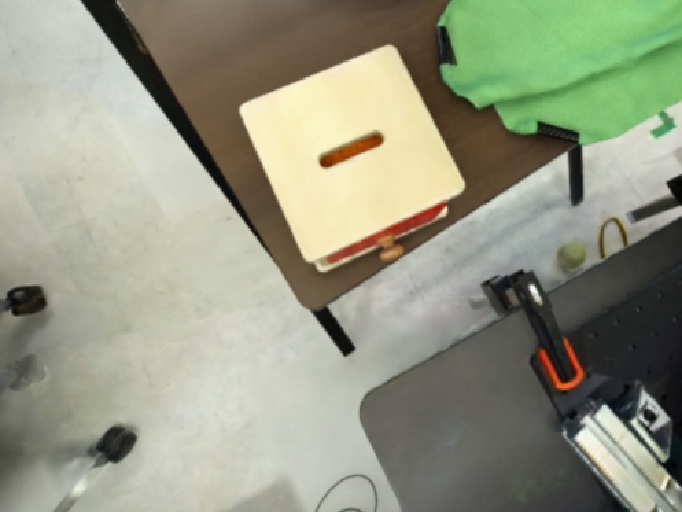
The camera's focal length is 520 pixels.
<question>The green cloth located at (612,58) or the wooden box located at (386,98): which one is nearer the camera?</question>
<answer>wooden box</answer>
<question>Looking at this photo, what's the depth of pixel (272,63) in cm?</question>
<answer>58</answer>
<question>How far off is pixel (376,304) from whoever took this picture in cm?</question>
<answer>123</answer>
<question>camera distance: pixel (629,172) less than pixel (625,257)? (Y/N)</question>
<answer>N</answer>
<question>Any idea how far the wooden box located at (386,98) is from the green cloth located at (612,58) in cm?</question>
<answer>30</answer>
